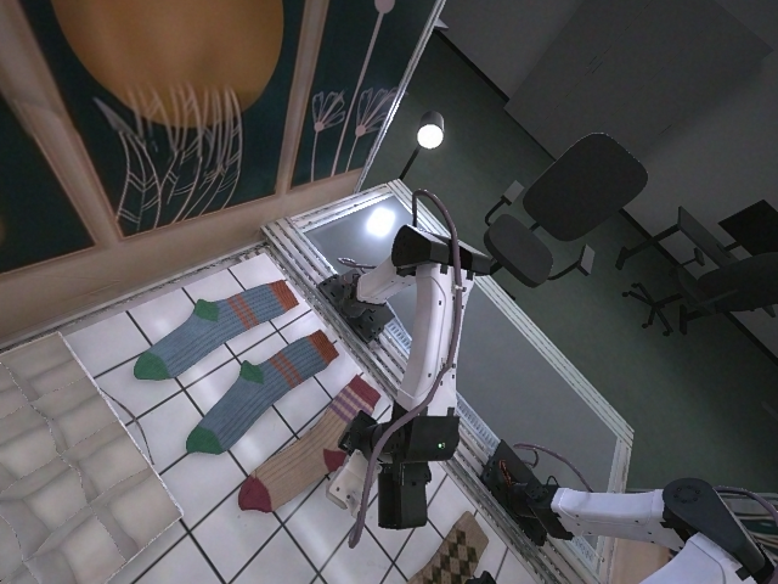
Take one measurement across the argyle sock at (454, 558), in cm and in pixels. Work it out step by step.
True size ~ 8.6 cm
Edges: (440, 547), (473, 572)
Size in the image = sqrt((473 - 440)**2 + (572 - 547)**2) = 41 px
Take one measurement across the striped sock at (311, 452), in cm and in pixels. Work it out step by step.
True size ~ 8.5 cm
Edges: (299, 439), (329, 471)
Size in the image = sqrt((329 - 299)**2 + (471 - 439)**2) = 44 px
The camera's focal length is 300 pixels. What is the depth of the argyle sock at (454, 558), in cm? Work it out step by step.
Depth = focal length * true size / size in the image = 300 * 8.6 / 41 = 62.9 cm
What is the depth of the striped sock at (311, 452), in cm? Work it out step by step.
Depth = focal length * true size / size in the image = 300 * 8.5 / 44 = 58.0 cm
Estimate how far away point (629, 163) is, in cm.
159.8
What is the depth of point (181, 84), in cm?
40.3
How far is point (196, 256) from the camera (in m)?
0.705
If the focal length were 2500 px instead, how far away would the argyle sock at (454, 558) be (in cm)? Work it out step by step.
Depth = focal length * true size / size in the image = 2500 * 8.6 / 41 = 524.4 cm
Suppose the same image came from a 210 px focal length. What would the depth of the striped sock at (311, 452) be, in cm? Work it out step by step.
Depth = focal length * true size / size in the image = 210 * 8.5 / 44 = 40.6 cm
